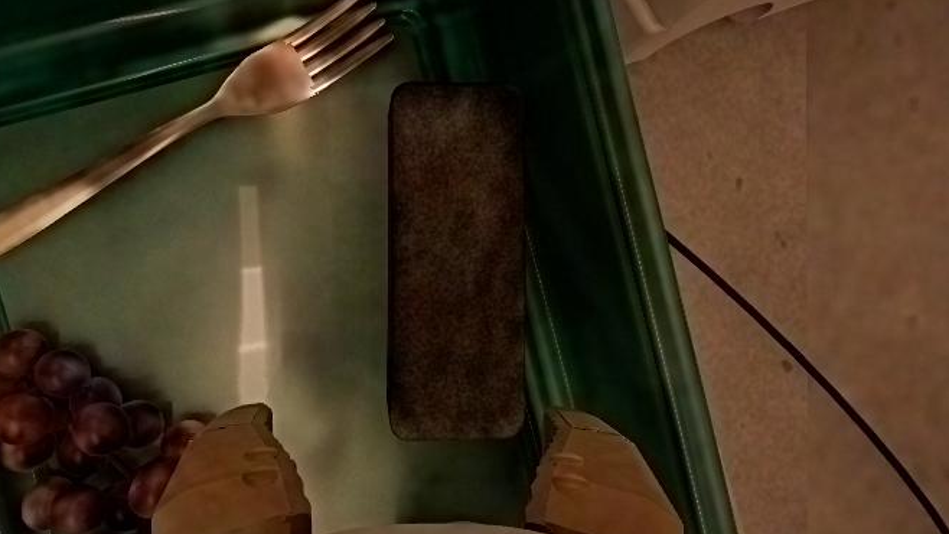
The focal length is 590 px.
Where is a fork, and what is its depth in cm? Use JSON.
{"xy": [279, 68], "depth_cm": 22.7}
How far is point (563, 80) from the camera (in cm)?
18.0
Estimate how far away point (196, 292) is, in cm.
23.2
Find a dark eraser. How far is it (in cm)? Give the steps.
Position in the image: (430, 186)
Opposite edges: (456, 82), (456, 440)
Apparent size = 440 − 82 = 358 px
Actual size ≈ 12.5 cm
Depth = focal length × actual size ÷ apparent size = 590 × 12.5 ÷ 358 = 20.6 cm
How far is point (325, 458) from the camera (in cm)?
23.8
